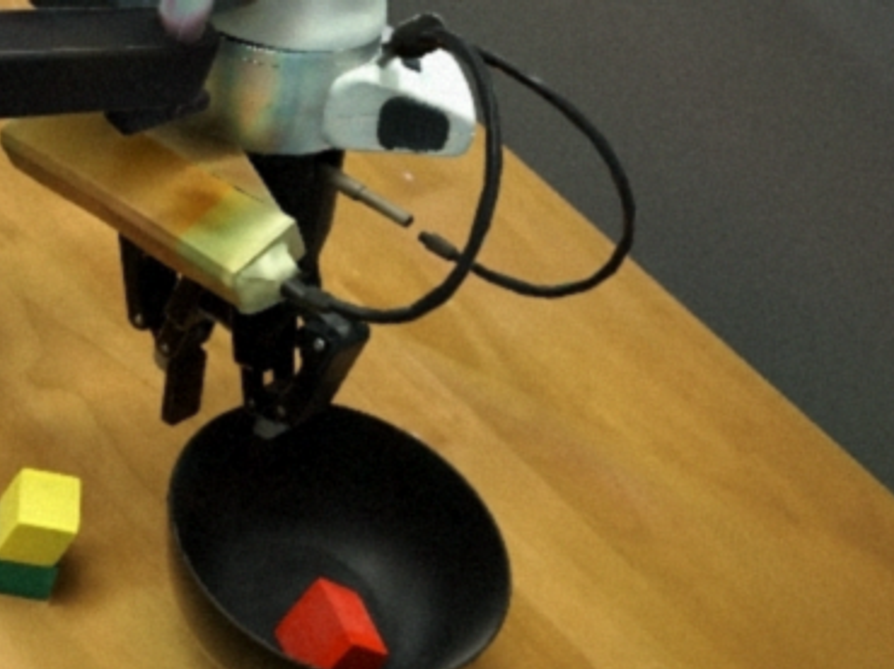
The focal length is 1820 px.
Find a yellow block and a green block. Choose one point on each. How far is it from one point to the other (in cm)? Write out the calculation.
Yellow block: at (35, 496), depth ≈ 82.3 cm
Green block: at (6, 576), depth ≈ 83.6 cm
Difference in the image plane ≈ 4.0 cm
Depth difference = 83.6 - 82.3 = 1.3 cm
Straight-line distance = √(difference in the image plane² + depth difference²) = √(4.0² + 1.3²) = 4.2 cm
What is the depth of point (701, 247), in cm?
123.4
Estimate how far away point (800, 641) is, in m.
1.02
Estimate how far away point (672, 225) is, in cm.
124.1
